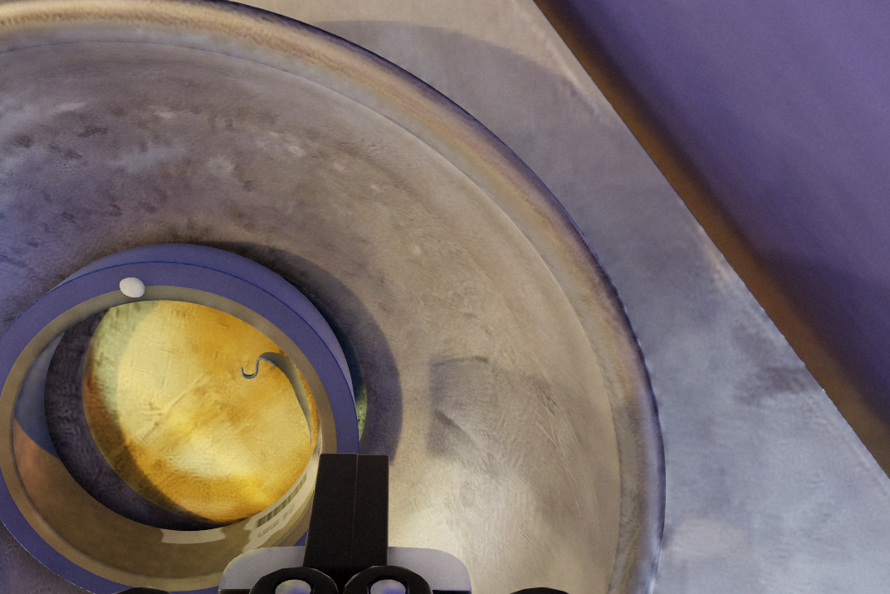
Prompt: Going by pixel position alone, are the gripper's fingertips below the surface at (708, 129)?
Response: Yes.

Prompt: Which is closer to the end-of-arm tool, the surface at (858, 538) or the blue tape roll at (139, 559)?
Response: Nearer: the blue tape roll

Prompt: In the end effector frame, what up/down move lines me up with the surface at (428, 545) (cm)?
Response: Just 4.9 cm down.

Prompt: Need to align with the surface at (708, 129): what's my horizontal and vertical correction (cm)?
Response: 9.1 cm to the right and 6.1 cm up, roughly.

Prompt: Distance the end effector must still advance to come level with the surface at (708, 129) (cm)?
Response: Something like 8.5 cm.

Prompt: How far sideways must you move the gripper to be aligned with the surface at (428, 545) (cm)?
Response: 1.8 cm to the right, roughly.

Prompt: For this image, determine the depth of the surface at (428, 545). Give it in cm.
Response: 21.9 cm from the camera.

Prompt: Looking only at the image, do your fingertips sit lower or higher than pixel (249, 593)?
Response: The fingertips are higher in the image.

